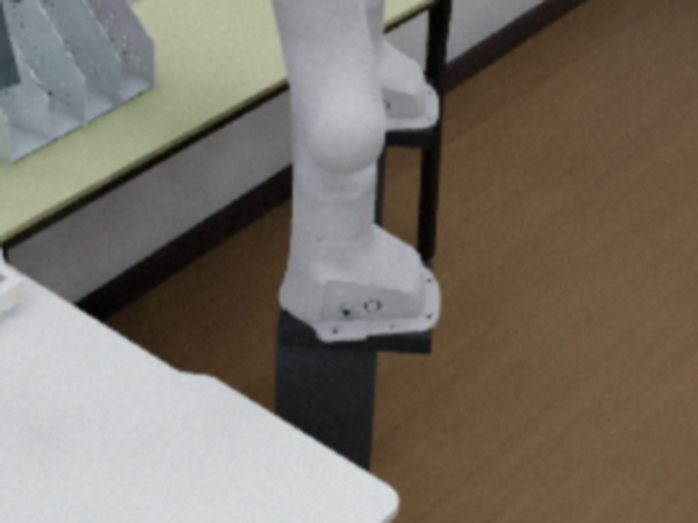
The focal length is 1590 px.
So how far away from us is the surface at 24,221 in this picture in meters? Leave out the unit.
2.45
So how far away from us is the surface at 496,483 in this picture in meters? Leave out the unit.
3.05
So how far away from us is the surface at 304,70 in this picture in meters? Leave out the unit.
1.92
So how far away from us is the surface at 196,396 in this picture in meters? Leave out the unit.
2.18
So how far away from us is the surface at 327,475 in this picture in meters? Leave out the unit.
2.08
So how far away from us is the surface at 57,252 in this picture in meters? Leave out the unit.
3.19
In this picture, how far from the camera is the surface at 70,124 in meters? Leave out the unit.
2.67
